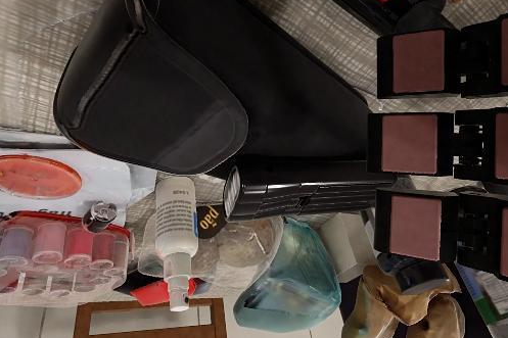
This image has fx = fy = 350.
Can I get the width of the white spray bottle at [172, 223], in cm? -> approx. 4 cm
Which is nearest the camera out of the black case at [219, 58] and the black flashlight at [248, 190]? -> the black case
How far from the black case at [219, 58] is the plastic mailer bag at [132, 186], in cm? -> approx. 20 cm
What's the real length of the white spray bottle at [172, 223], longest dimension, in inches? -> approx. 3 in
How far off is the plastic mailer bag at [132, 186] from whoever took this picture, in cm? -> approx. 31 cm
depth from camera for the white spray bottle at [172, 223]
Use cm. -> approx. 29 cm
